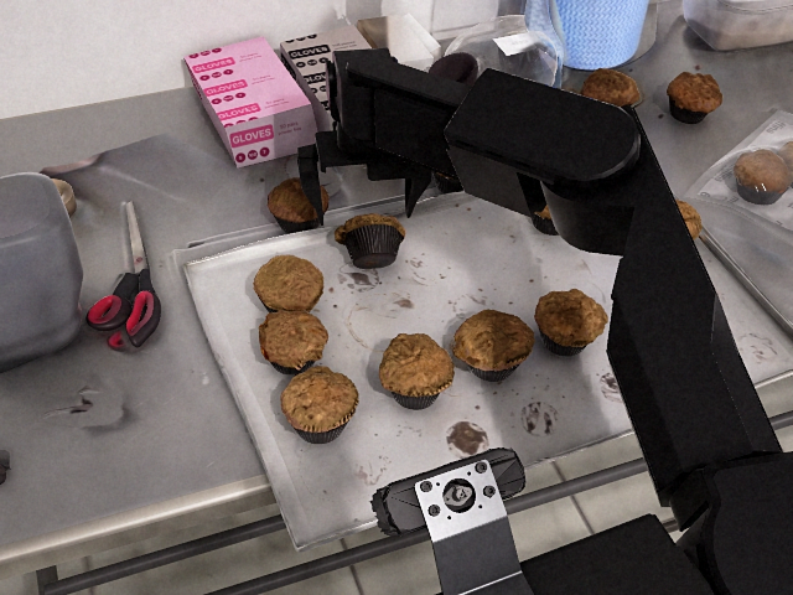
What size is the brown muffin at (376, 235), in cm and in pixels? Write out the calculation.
Physical span ≈ 7.1 cm
Opposite edges: (349, 256), (398, 220)
Span in pixels = √((398 − 349)² + (256 − 220)²) = 61 px
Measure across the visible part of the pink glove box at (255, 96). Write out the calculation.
Physical span ≈ 12.3 cm
Opposite edges: (211, 120), (292, 77)
Span in pixels = √((292 − 211)² + (120 − 77)²) = 92 px
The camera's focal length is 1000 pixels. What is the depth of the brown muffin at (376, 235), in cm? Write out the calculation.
Distance from the camera = focal length × physical span / span in pixels = 1000 × 7.1 / 61 = 116.4 cm
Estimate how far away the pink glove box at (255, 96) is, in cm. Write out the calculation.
Distance from the camera = focal length × physical span / span in pixels = 1000 × 12.3 / 92 = 133.7 cm
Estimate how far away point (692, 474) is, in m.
0.685
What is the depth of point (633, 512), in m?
2.037
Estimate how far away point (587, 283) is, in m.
1.188
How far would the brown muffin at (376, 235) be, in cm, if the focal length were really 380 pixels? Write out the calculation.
Distance from the camera = focal length × physical span / span in pixels = 380 × 7.1 / 61 = 44.2 cm
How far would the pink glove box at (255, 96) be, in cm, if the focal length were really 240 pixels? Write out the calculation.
Distance from the camera = focal length × physical span / span in pixels = 240 × 12.3 / 92 = 32.1 cm
